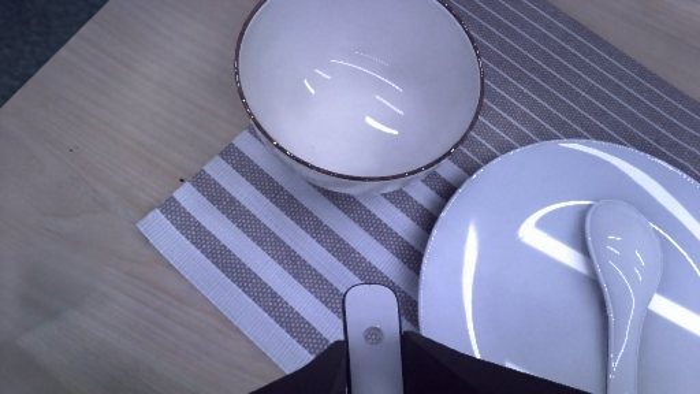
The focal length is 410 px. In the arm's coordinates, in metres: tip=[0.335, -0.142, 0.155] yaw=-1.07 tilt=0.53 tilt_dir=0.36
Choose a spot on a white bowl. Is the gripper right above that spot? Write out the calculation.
White bowl: at (419, 93)
Going straight down, the gripper lands at: (345, 349)
Error right in the picture: about 0.041 m
Error up in the picture: about 0.142 m
Picture right, in the arm's axes = (cos(yaw), sin(yaw)) = (cos(-1.07), sin(-1.07)) = (0.480, -0.877)
Picture up, in the arm's axes = (-sin(yaw), cos(yaw)) = (0.877, 0.480)
Move = error right * picture right + error up * picture up = 0.041 * (0.480, -0.877) + 0.142 * (0.877, 0.480) = (0.144, 0.032) m
New position = tip + move = (0.335, -0.142) + (0.144, 0.032) = (0.479, -0.110) m
Length of the move = sqrt(0.144^2 + 0.032^2) = 0.148 m
Lined up (within 0.02 m)? 0.148 >= 0.02, so no
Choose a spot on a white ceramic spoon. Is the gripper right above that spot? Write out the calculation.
White ceramic spoon: at (636, 281)
Going straight down, the gripper lands at: (345, 349)
Error right in the picture: about 0.144 m
Error up in the picture: about 0.033 m
Picture right, in the arm's axes = (cos(yaw), sin(yaw)) = (cos(-1.07), sin(-1.07)) = (0.480, -0.877)
Picture up, in the arm's axes = (-sin(yaw), cos(yaw)) = (0.877, 0.480)
Move = error right * picture right + error up * picture up = 0.144 * (0.480, -0.877) + 0.033 * (0.877, 0.480) = (0.098, -0.110) m
New position = tip + move = (0.335, -0.142) + (0.098, -0.110) = (0.433, -0.252) m
Length of the move = sqrt(0.098^2 + (-0.110)^2) = 0.147 m
Lined up (within 0.02 m)? 0.147 >= 0.02, so no
